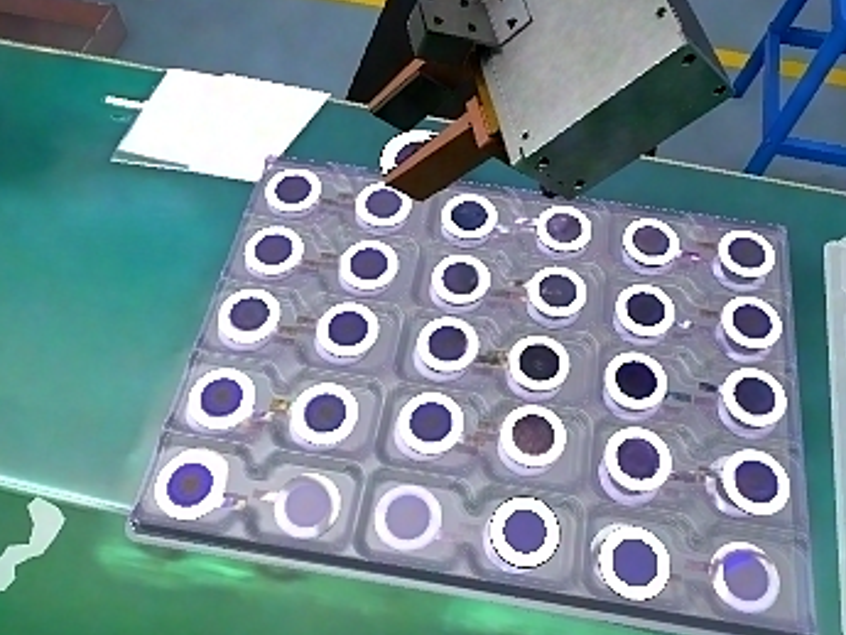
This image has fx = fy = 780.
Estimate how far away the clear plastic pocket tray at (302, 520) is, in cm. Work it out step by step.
Physical size ≈ 41.3 cm
Edges: (196, 339), (801, 441)
Apparent size = √((801 − 196)² + (441 − 339)²) = 614 px
Distance = focal length × physical size ÷ apparent size = 780 × 41.3 ÷ 614 = 52.5 cm
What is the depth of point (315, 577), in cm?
49.3
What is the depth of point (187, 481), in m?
0.49
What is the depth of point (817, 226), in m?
0.65
